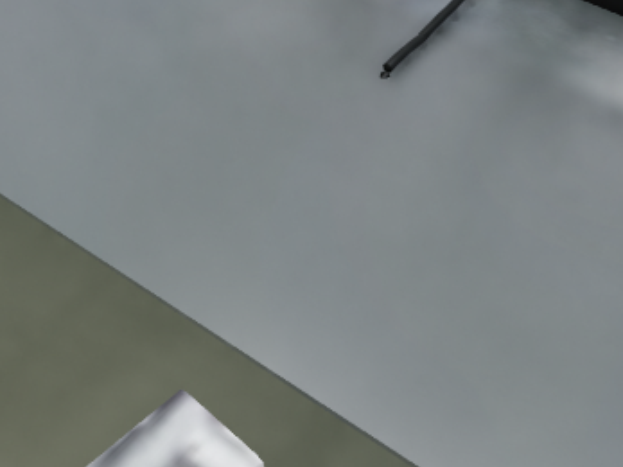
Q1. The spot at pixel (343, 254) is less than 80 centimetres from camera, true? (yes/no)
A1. Yes

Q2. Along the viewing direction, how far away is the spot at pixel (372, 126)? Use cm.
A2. 41.2

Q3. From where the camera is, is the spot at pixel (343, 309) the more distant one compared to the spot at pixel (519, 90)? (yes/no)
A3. No

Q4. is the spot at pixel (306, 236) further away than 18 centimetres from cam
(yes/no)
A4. Yes

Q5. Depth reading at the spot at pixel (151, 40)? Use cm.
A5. 44.3

